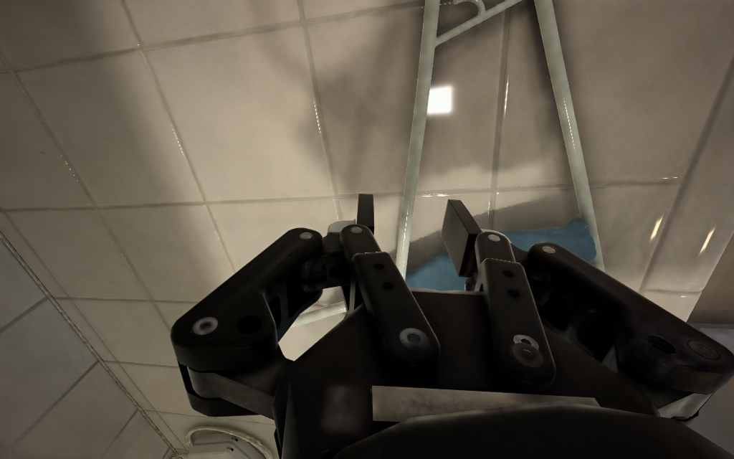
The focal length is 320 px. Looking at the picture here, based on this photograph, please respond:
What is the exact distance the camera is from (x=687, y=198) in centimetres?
20.4

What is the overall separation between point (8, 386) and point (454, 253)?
47.4 centimetres

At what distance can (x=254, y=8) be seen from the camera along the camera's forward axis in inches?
7.39

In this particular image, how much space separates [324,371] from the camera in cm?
7.0

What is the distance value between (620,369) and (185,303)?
36.2 cm

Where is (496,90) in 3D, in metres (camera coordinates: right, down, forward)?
(0.076, -0.082, 0.189)

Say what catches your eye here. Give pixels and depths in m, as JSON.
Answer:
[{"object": "white hanger", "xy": [424, 87], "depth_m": 0.169}, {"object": "white cable", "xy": [254, 442], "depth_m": 0.463}]

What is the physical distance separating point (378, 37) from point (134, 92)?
175 millimetres

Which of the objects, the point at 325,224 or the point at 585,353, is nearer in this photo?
the point at 585,353

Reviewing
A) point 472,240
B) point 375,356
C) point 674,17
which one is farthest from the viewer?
point 674,17

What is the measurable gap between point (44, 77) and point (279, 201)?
186 millimetres

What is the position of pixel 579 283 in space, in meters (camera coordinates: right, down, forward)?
(0.069, 0.017, 0.104)

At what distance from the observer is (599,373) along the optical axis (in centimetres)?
7.4

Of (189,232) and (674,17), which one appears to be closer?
(674,17)

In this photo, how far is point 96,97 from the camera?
9.18 inches

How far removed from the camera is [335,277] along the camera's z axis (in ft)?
0.40

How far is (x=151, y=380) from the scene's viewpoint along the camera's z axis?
1.416 ft

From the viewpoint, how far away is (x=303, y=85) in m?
0.20
